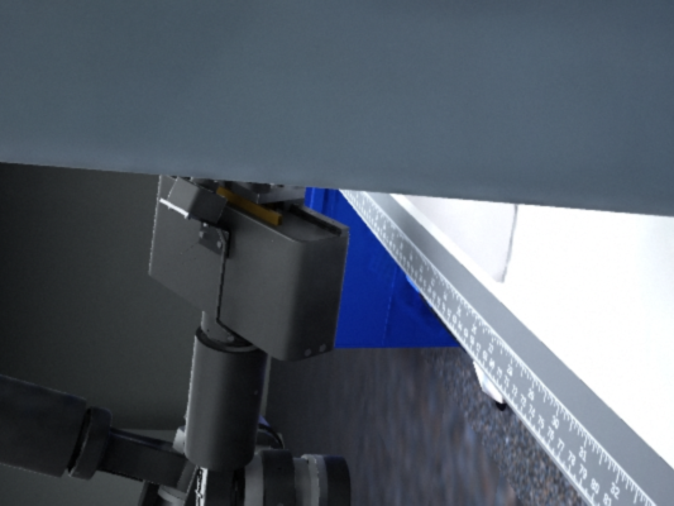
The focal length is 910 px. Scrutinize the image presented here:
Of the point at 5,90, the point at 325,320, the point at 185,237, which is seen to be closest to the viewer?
the point at 5,90

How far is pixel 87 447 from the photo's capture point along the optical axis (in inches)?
35.04

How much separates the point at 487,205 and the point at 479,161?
12.57 inches

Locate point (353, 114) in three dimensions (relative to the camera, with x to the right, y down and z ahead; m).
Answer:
(0.002, -0.017, 0.111)

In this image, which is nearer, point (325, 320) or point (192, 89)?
point (192, 89)

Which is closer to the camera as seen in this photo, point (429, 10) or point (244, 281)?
point (429, 10)

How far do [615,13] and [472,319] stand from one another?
34.6 centimetres

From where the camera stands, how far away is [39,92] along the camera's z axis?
104 mm

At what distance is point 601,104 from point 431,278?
0.41 metres

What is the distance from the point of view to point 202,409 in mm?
585

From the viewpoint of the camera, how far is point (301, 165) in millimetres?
112

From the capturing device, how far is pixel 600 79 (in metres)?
0.12

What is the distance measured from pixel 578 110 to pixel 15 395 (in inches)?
33.29

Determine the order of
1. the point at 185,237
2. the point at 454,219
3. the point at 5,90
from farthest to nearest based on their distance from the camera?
the point at 185,237 → the point at 454,219 → the point at 5,90

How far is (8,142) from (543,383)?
29.5 centimetres

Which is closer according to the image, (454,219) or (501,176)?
(501,176)

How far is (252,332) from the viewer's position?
1.764 ft

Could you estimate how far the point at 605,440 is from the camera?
1.030ft

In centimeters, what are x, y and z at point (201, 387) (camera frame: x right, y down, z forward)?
(-8.6, 8.6, 58.2)

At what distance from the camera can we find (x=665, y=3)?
4.46 inches

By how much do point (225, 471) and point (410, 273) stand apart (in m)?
0.18

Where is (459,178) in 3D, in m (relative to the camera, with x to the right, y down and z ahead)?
(0.016, -0.009, 0.116)

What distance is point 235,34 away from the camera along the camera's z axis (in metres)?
0.11
